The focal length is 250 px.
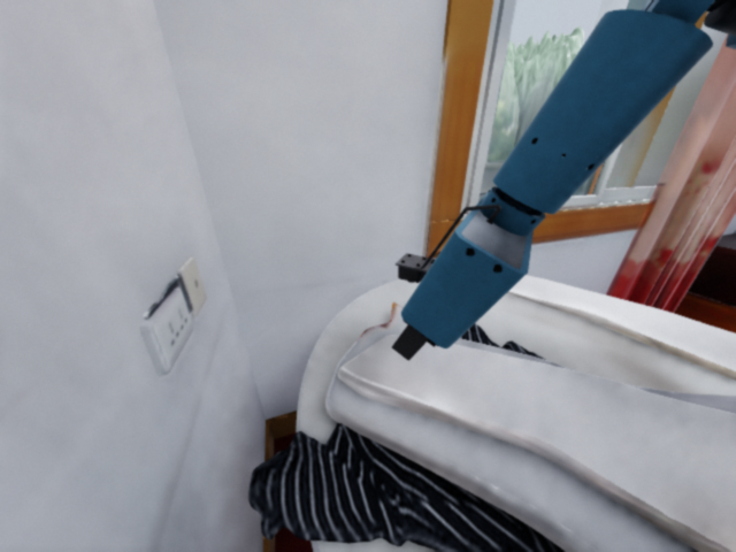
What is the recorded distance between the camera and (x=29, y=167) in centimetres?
18.1

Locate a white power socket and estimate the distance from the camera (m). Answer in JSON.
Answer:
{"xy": [175, 331], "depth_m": 0.337}

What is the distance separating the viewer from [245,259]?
714 mm

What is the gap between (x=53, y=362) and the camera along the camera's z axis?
0.580 ft

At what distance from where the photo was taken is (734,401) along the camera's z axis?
0.286m

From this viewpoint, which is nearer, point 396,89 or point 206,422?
point 206,422

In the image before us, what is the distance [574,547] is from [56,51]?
0.613 meters

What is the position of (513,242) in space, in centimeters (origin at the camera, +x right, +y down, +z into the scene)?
(9.6, -2.2, 16.2)

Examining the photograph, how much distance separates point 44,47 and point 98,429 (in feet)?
1.075

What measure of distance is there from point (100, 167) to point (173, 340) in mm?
213

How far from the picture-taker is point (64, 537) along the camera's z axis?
167 mm

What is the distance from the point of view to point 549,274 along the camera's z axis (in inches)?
48.67

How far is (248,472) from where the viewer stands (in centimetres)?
63.5

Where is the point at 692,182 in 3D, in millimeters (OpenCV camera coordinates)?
(1535, -443, 1158)

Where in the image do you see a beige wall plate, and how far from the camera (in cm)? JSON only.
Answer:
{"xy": [192, 275], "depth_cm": 44.5}

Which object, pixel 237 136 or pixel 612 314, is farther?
pixel 237 136

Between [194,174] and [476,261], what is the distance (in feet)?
2.172

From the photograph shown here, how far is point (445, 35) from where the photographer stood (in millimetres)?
652

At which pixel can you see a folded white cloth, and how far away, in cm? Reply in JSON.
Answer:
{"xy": [564, 518], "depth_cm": 20.4}

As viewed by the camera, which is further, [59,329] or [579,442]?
[579,442]
